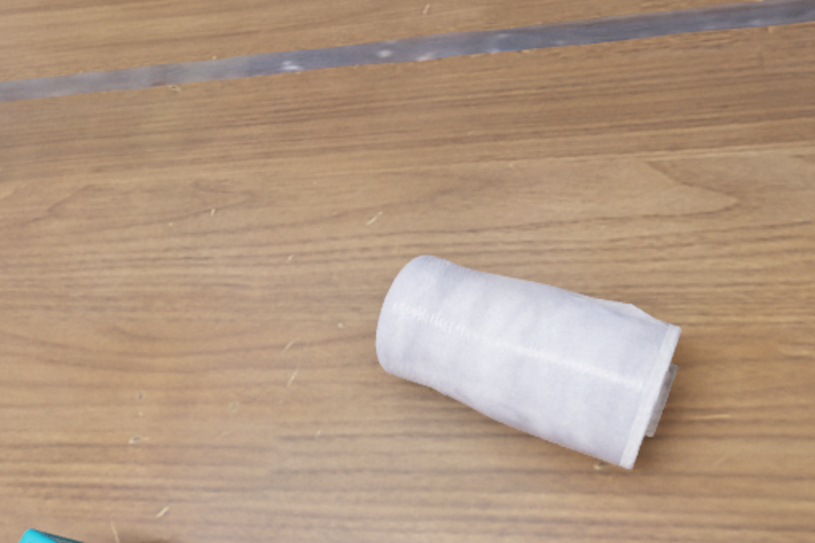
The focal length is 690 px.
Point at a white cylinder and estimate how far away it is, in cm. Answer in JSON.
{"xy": [463, 352], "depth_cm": 22.9}
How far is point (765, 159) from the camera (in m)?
0.287
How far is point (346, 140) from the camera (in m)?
0.341
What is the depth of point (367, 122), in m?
0.343
